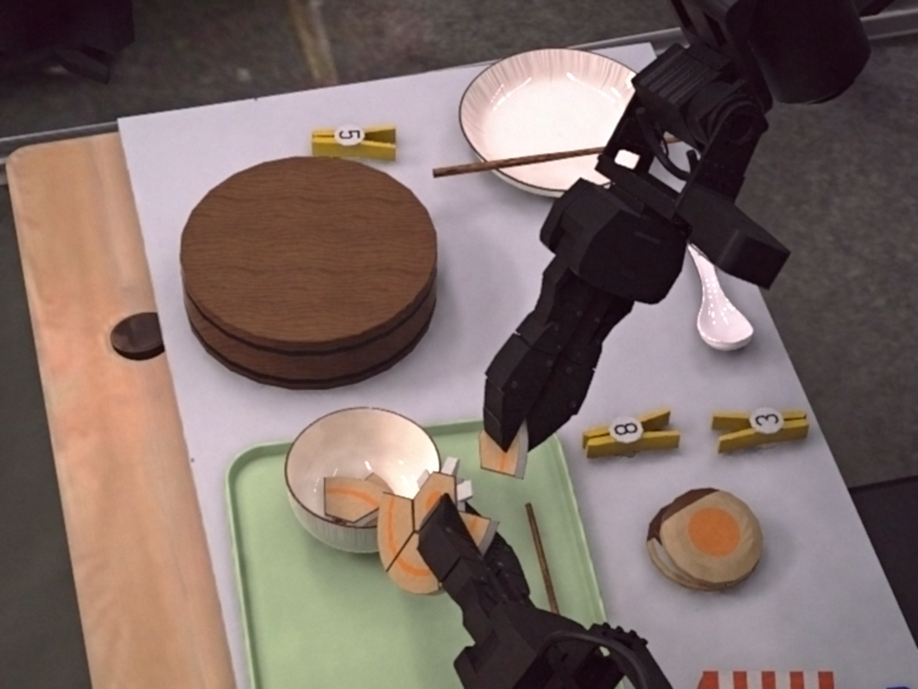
The bun at (714, 522) has a width of 8 centimetres.
The bun at (714, 522) lies at a distance from the white ceramic soup spoon at (722, 321) of about 23 centimetres.
The estimated width of the round brown wooden block at (314, 250) is 21 centimetres.
